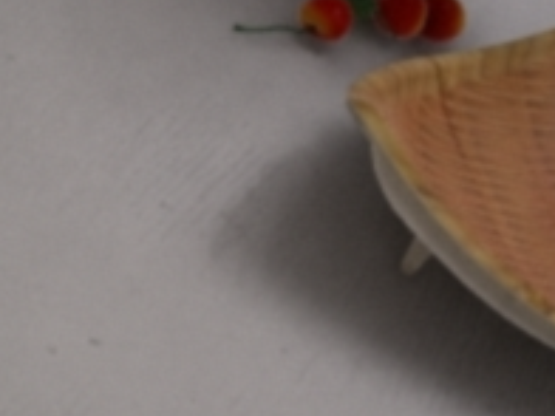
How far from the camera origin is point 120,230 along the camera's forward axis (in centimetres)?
56.2

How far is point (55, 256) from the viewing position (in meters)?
0.537

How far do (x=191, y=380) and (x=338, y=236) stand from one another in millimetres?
117

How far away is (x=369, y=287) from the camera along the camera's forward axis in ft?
1.978

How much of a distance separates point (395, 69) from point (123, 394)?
0.649ft

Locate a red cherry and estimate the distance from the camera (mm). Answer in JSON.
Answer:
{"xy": [318, 18], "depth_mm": 705}

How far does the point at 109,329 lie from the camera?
0.522 meters

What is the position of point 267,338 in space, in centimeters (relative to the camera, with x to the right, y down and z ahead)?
(-0.3, 4.3, 55.5)

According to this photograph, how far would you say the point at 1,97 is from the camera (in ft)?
1.927

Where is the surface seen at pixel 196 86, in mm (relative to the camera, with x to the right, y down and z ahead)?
(-31, -47, 651)

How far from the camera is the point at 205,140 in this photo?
2.053 ft

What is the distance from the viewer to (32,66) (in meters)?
0.610

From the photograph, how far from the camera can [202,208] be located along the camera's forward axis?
1.945 feet
